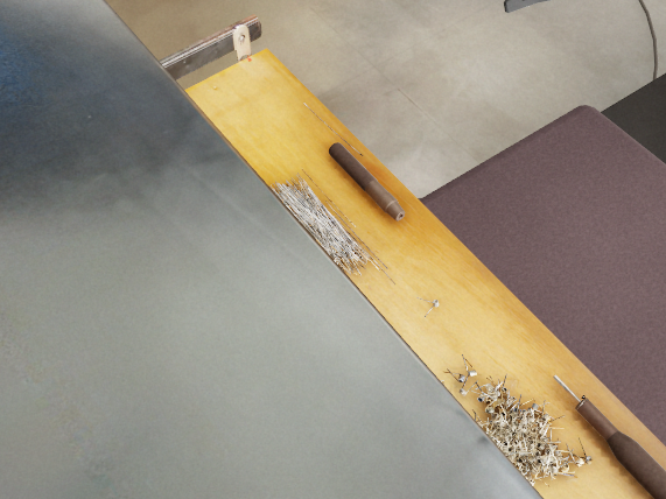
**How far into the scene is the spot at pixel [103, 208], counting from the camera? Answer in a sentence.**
The distance from the camera to the spot at pixel [103, 208] is 52.4 cm.

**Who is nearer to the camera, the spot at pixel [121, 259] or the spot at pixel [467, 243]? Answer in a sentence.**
In the depth comparison of the spot at pixel [121, 259] and the spot at pixel [467, 243], the closer one is the spot at pixel [121, 259].

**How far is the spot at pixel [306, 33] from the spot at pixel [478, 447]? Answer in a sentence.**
A string stretched from the spot at pixel [306, 33] to the spot at pixel [478, 447] would measure 152.1 cm.

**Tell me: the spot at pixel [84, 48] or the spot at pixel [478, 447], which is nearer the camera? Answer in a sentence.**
Comparing how far the spot at pixel [84, 48] and the spot at pixel [478, 447] are from the camera, the nearer is the spot at pixel [478, 447].

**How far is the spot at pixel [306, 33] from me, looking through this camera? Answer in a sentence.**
The image puts the spot at pixel [306, 33] at a depth of 183.8 cm.

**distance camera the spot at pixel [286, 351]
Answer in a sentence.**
The spot at pixel [286, 351] sits 46.6 cm from the camera.

